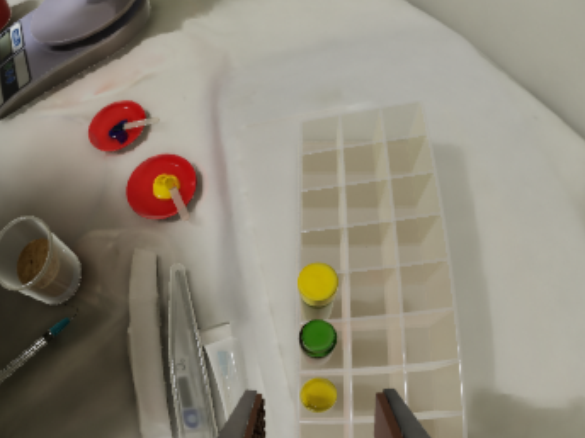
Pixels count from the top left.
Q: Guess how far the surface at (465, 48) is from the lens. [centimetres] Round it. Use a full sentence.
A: The surface at (465, 48) has a depth from the camera of 39 cm.
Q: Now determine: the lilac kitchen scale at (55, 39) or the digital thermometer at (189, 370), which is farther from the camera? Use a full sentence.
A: Between the lilac kitchen scale at (55, 39) and the digital thermometer at (189, 370), the more distant from the lens is the lilac kitchen scale.
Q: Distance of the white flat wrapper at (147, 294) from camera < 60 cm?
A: Yes
